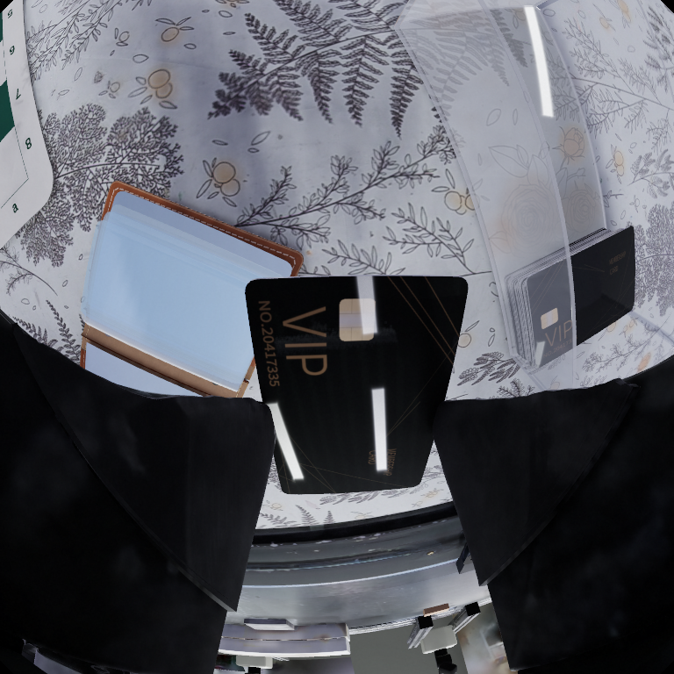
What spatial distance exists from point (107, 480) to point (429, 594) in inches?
22.89

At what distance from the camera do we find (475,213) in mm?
139

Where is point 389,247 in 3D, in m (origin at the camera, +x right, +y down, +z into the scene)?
(0.024, -0.042, 0.145)

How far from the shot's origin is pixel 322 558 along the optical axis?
0.936ft

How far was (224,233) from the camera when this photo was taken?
0.433ft

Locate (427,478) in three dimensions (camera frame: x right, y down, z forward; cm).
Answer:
(7.1, 11.1, 22.9)

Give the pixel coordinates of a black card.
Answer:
[371,342]

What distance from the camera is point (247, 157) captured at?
0.395ft

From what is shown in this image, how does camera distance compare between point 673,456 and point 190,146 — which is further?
point 190,146

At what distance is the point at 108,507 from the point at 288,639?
69.0 cm

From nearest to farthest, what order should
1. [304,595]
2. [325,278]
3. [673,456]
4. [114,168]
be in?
[673,456] < [325,278] < [114,168] < [304,595]

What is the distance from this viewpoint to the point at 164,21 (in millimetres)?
81

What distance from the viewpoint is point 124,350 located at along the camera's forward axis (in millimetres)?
154

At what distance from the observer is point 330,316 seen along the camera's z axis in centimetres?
7.7

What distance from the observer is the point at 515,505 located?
0.048 m

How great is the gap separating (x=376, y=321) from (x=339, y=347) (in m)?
0.012

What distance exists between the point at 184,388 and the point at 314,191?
0.126 metres

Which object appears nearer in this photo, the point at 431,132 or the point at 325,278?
the point at 325,278
